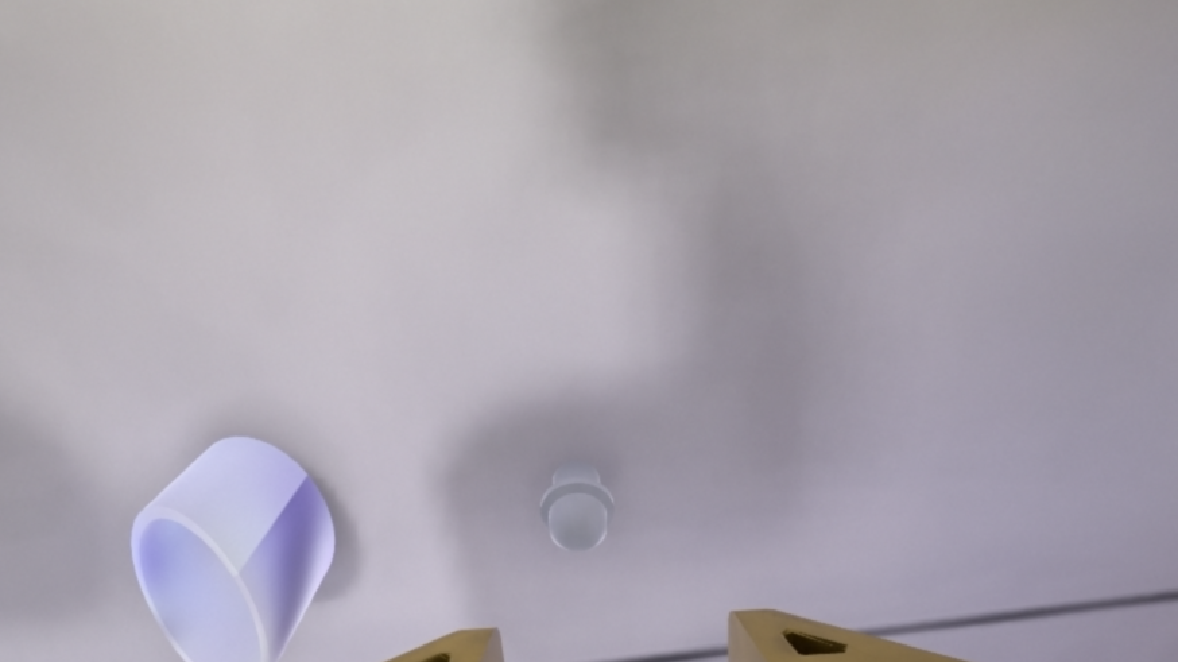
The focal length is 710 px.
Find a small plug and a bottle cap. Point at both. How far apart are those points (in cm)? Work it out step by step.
Small plug: at (573, 523), depth ≈ 10.0 cm
Bottle cap: at (254, 566), depth ≈ 9.5 cm
Gap across the image ≈ 4.3 cm
Depth gap = 10.0 − 9.5 = 0.5 cm
Straight-line distance = √(gap across the image² + depth gap²) = √(4.3² + 0.5²) = 4.3 cm
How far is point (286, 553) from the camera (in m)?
0.102
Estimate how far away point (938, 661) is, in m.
0.069
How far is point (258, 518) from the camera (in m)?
0.099
